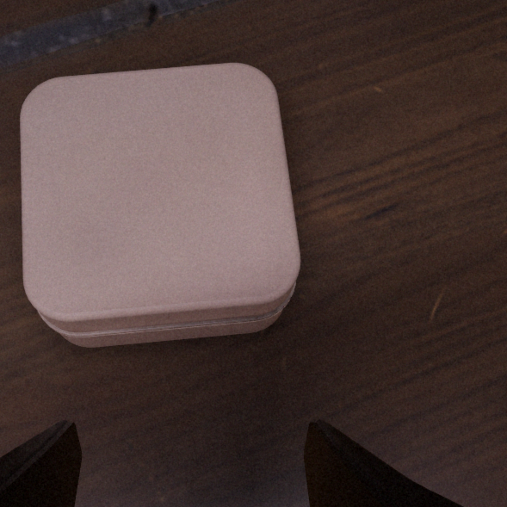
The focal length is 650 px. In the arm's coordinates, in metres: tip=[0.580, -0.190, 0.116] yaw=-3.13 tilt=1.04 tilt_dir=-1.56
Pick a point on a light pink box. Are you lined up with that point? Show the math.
Light pink box: at (162, 150)
Going straight down, the gripper lands at: (199, 460)
Offset right in the image ≈ -0.013 m
Offset up in the image ≈ 0.108 m
Image right, in the arm's axes = (cos(yaw), sin(yaw)) = (cos(-3.13), sin(-3.13)) = (-1.000, -0.012)
Image up, in the arm's axes = (-sin(yaw), cos(yaw)) = (0.012, -1.000)
Move = offset right * image right + offset up * image up = -0.013 * (-1.000, -0.012) + 0.108 * (0.012, -1.000) = (0.014, -0.108) m
Target = tip + move = (0.580, -0.190) + (0.014, -0.108) = (0.594, -0.298) m
Distance to move = sqrt(0.014^2 + (-0.108)^2) = 0.109 m
Lined up (within 0.02 m)? 0.109 >= 0.02, so no
